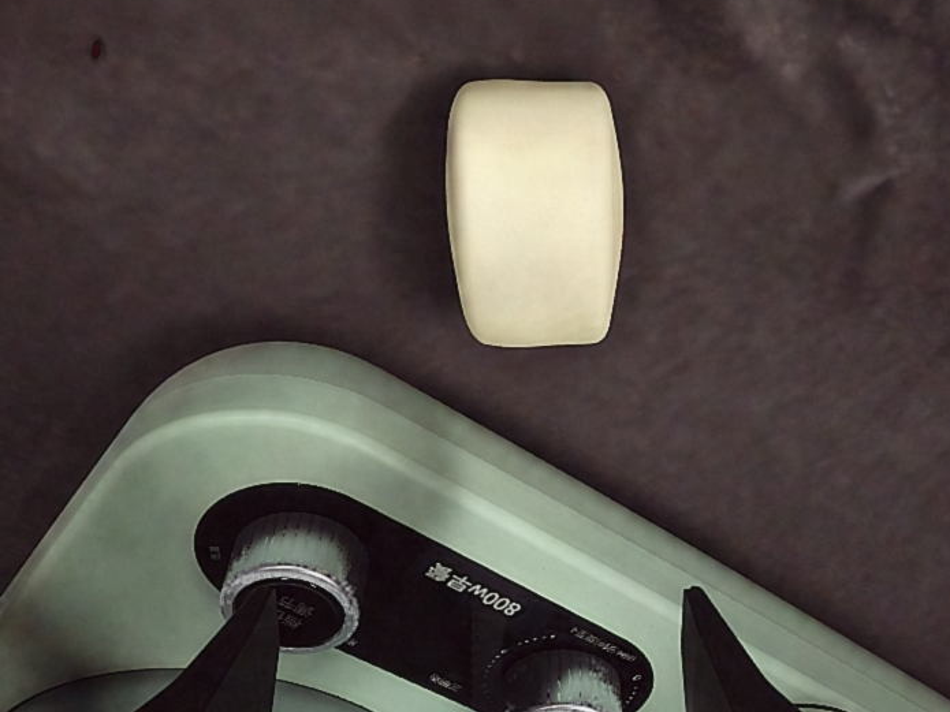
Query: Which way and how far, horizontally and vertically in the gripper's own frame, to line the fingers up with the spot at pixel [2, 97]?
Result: 114 mm to the left, 81 mm up
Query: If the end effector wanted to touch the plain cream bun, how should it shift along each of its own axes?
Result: 16 mm to the right, 55 mm up, 60 mm forward
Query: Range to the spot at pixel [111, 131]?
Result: 242 mm
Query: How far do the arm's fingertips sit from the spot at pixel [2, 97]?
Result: 170 mm
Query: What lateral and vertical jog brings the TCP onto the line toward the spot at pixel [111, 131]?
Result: 91 mm to the left, 73 mm up
